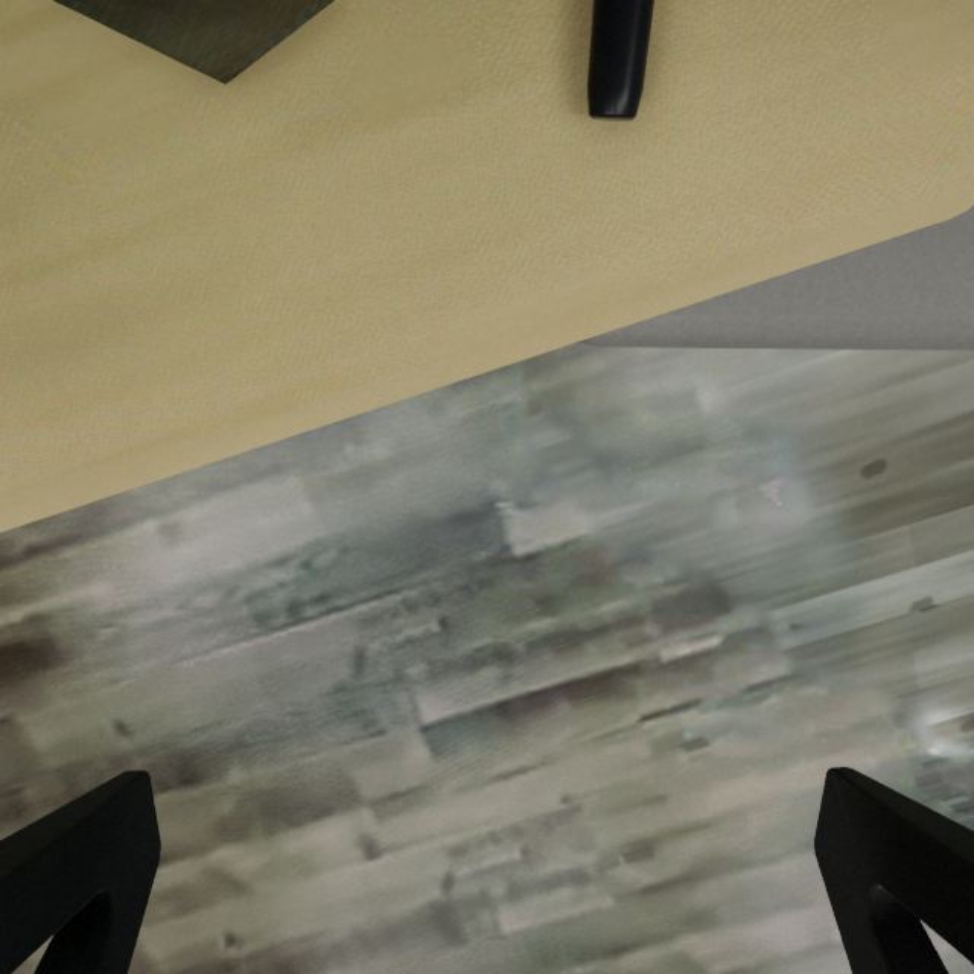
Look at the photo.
<question>How far away along the pointing direction is the marker from the gripper fingertips?
[a] 0.093 m [b] 0.167 m</question>
<answer>[b] 0.167 m</answer>
<question>Quick one: is the marker leftward of the tool tip?
[a] Yes [b] No</question>
<answer>[b] No</answer>
<question>Horizontally speaking, is the spot at (x=611, y=0) right of the tool tip?
[a] Yes [b] No</question>
<answer>[a] Yes</answer>
<question>does the gripper need to shift left to line up with the spot at (x=639, y=73)
[a] No [b] Yes</question>
<answer>[a] No</answer>
